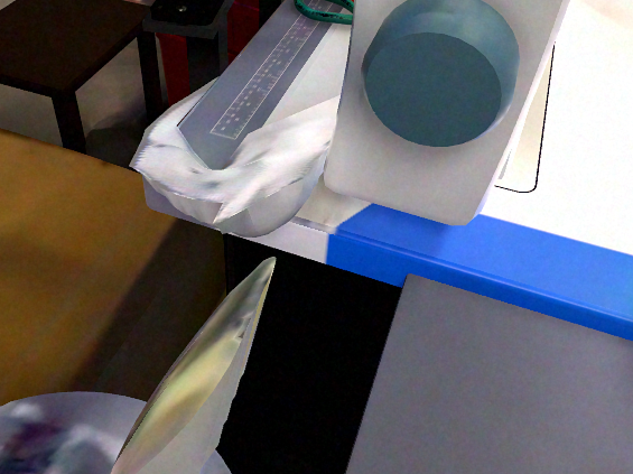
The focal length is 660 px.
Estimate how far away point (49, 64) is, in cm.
120.4
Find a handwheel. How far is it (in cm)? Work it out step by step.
Location: (455, 96)
Endpoints: (375, 35), (510, 103)
Apparent span = √((510 - 375)² + (103 - 35)²) = 151 px
Physical span ≈ 7.3 cm
Distance from the camera = focal length × physical span / apparent span = 660 × 7.3 / 151 = 31.9 cm
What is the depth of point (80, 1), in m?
1.396
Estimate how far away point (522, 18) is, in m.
0.328
